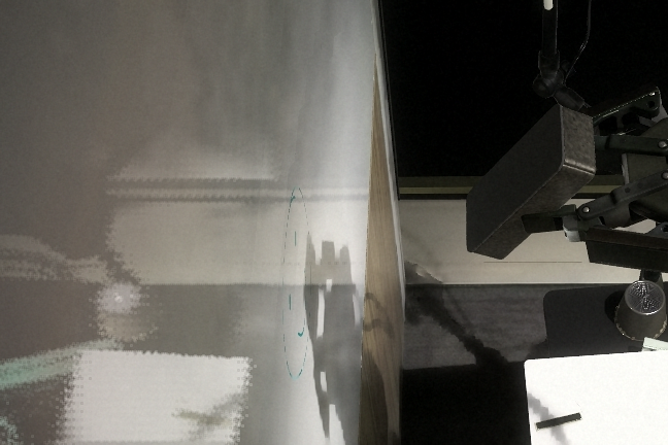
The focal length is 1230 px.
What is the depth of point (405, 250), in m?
2.667
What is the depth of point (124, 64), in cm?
49.3
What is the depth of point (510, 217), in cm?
84.0
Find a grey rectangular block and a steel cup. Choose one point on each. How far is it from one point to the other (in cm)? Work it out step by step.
Grey rectangular block: at (554, 159), depth ≈ 79.7 cm
Steel cup: at (639, 302), depth ≈ 167.0 cm
Offset across the image ≈ 27.3 cm
Depth offset = 167.0 - 79.7 = 87.3 cm
Total distance = √(offset across the image² + depth offset²) = √(27.3² + 87.3²) = 91.5 cm
